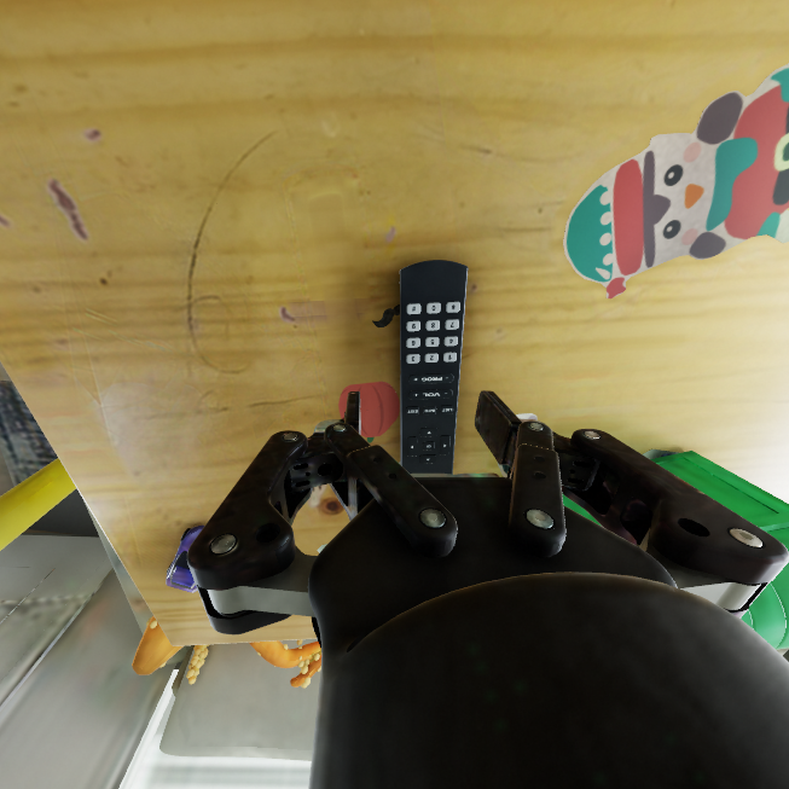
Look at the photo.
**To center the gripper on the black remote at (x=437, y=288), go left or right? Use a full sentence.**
With respect to the fingers, the black remote is located on the right.

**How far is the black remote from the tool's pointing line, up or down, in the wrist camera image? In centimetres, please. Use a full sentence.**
In end-effector coordinates, the vertical delta from the gripper's pointing axis to the black remote is 5.8 centimetres up.

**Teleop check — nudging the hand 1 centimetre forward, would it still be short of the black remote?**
Yes.

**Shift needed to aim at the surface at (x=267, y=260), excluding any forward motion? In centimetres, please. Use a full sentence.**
The lateral and vertical move bringing the gripper in line with the surface at (x=267, y=260) is 8.4 centimetres left and 7.2 centimetres up.

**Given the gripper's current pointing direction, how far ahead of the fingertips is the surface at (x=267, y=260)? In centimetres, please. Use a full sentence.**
The approach-axis offset between the TCP and the surface at (x=267, y=260) is 3.9 centimetres.

